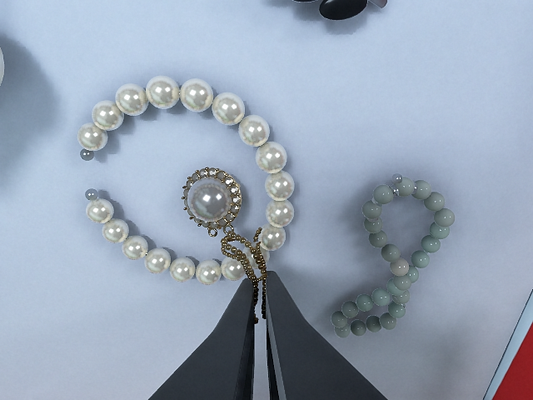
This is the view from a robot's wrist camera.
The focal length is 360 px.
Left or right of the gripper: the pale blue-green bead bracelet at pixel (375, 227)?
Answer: Right
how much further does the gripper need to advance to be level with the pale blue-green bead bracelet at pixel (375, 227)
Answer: Roughly 0.3 inches
